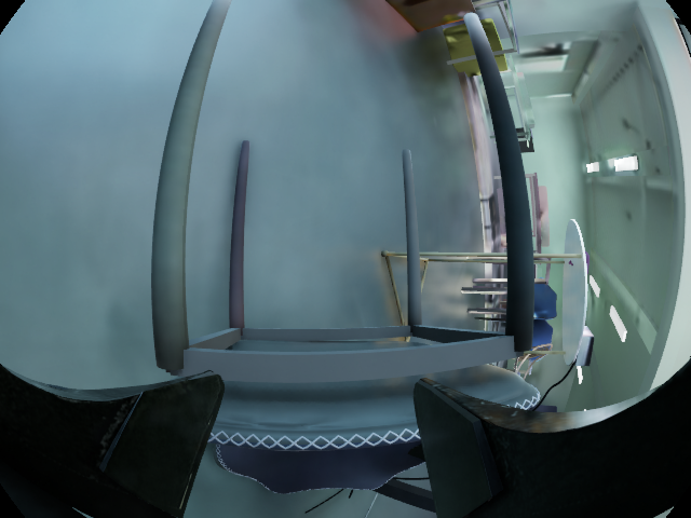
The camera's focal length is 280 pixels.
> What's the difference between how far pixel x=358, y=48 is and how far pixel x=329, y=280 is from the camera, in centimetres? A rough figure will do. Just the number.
13
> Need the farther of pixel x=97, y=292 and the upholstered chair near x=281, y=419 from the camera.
pixel x=97, y=292
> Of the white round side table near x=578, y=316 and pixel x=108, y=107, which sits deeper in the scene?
white round side table near x=578, y=316
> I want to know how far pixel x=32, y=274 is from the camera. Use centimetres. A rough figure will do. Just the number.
23
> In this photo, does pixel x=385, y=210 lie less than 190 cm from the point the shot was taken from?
yes
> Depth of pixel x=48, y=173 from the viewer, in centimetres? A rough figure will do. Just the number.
24
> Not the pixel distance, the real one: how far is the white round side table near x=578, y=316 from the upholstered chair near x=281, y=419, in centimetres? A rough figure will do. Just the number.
87
